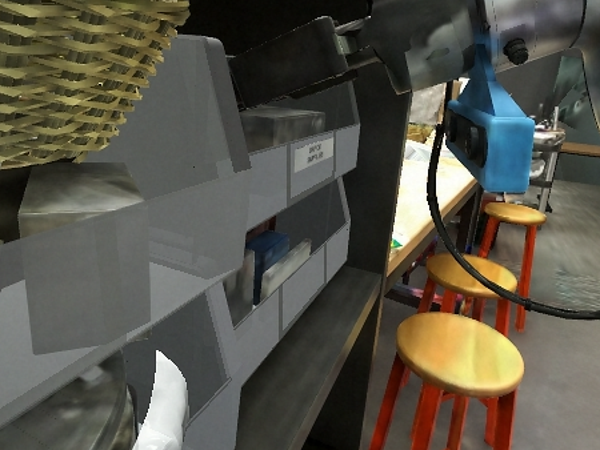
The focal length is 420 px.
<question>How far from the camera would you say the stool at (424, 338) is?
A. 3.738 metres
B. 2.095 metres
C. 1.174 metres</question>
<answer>C</answer>
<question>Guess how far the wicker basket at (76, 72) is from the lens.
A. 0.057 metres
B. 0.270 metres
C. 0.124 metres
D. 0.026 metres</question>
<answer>C</answer>
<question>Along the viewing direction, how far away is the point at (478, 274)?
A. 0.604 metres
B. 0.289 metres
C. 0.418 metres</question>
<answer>C</answer>
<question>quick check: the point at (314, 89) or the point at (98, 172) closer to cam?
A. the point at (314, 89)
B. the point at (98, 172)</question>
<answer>B</answer>
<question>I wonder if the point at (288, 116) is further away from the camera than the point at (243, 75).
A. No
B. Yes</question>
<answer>B</answer>
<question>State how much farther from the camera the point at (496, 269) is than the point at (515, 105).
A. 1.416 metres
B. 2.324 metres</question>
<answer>A</answer>
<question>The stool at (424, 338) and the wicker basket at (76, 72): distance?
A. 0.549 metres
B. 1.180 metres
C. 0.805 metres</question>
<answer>B</answer>
